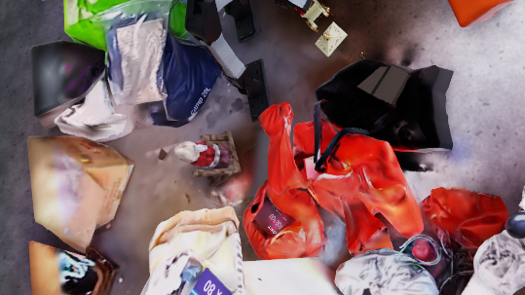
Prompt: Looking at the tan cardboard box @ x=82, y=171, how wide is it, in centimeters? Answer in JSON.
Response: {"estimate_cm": 32}

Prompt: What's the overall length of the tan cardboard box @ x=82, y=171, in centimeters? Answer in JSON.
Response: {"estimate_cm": 45}

